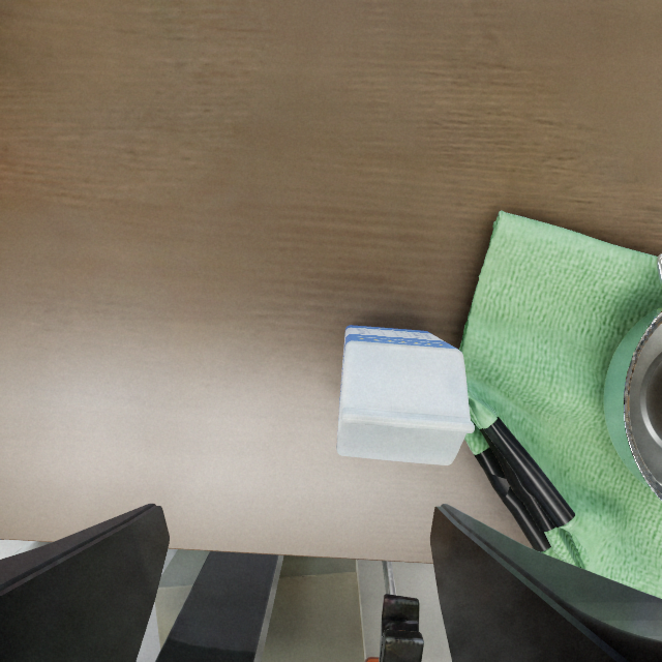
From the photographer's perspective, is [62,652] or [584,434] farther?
[584,434]

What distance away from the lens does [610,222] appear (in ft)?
0.889

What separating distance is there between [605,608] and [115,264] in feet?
0.843

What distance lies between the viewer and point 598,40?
26.5 cm

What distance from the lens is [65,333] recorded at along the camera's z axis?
0.279 meters

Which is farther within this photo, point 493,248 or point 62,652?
point 493,248

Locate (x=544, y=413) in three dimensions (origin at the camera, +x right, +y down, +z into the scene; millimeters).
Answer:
(94, 36, 267)

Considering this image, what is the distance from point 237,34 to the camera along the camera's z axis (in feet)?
0.880

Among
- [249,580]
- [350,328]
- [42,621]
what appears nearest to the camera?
[42,621]

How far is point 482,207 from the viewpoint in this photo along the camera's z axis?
27.1cm

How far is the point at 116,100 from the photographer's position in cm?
27.1

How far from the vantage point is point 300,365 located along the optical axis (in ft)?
0.913

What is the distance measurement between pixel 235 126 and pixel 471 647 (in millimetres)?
235

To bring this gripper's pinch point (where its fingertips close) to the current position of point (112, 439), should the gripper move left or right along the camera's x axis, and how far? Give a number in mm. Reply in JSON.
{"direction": "left", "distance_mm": 95}

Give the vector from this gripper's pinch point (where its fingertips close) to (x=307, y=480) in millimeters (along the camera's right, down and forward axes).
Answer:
(-4, 31, 157)

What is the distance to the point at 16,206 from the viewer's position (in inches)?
10.85

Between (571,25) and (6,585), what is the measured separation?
0.291 meters

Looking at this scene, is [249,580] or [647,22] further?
[249,580]

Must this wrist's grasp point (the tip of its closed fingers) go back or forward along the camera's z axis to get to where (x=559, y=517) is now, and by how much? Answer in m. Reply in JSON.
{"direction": "forward", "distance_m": 0.120}

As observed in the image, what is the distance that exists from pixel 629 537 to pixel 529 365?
90 mm

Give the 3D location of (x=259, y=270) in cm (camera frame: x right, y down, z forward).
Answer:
(-3.3, -2.7, 27.5)

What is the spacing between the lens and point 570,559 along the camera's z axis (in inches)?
10.05

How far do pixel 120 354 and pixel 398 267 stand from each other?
13.4cm

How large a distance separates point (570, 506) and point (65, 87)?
0.284 m

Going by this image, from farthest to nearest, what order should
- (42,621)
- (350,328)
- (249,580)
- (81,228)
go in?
(249,580) > (81,228) > (350,328) > (42,621)

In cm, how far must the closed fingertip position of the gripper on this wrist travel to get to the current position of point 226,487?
16.7

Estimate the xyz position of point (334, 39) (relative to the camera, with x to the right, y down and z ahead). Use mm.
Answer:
(2, -128, 267)
